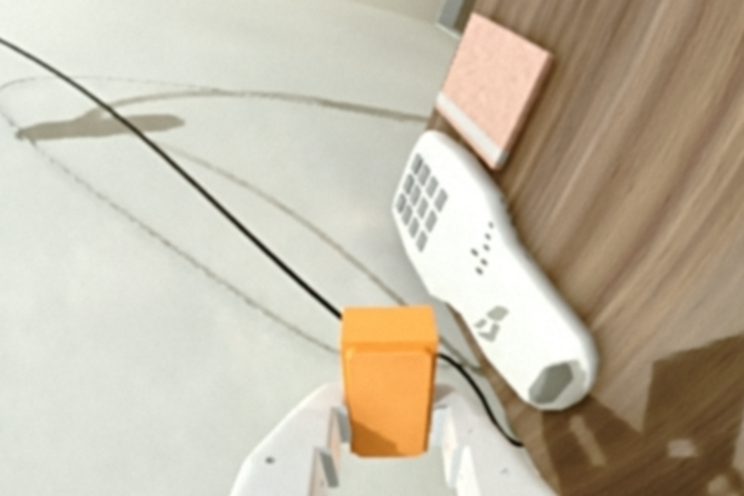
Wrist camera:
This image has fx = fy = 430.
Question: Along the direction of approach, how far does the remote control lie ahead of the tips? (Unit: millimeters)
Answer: About 140 mm.

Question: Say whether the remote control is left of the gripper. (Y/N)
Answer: N

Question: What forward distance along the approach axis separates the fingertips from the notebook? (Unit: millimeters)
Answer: The notebook is 178 mm ahead.

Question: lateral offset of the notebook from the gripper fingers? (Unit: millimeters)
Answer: 85 mm to the right or so.

